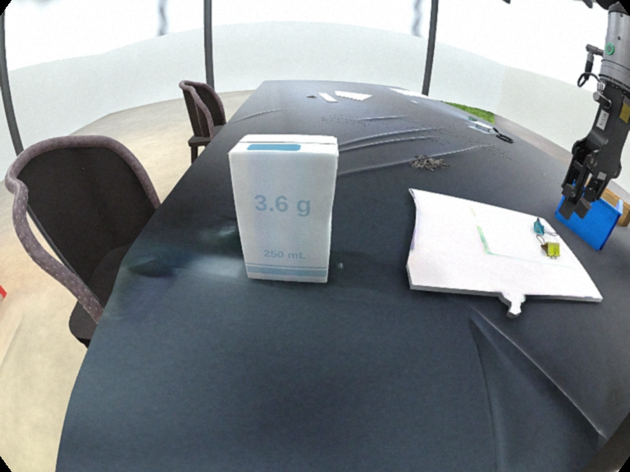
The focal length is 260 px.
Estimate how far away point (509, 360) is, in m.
0.144
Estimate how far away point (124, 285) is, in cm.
19.0
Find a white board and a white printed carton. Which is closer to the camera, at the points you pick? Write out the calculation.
White board: at (496, 254), depth ≈ 22.8 cm
White printed carton: at (298, 218), depth ≈ 16.9 cm
Comparison: 16.9 < 22.8
Answer: white printed carton
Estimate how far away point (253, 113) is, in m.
0.730
